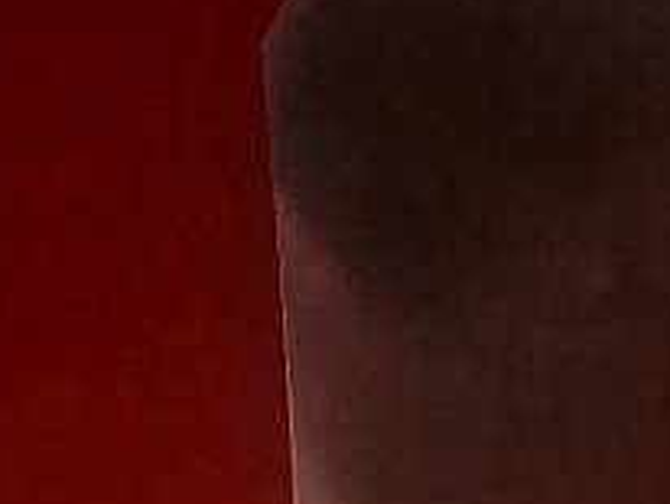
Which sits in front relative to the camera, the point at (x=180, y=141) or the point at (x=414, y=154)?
point at (x=414, y=154)
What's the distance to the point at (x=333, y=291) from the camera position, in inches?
2.8
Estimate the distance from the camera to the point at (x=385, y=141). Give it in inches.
2.6
